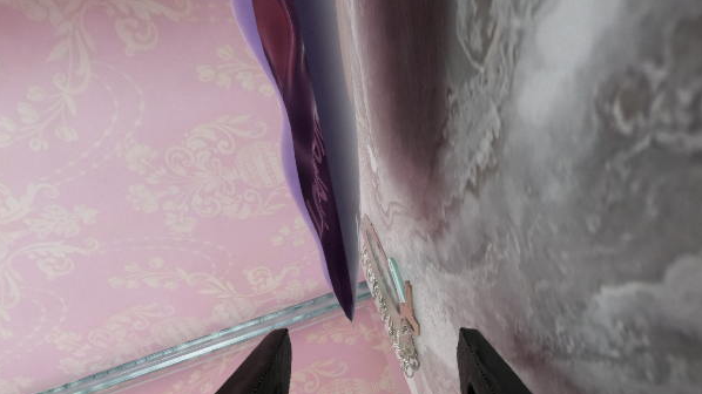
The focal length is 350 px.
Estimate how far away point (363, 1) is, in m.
0.14
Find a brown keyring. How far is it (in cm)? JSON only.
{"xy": [404, 324], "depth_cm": 29.2}
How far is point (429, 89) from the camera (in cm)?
10.5
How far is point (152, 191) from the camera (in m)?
0.54
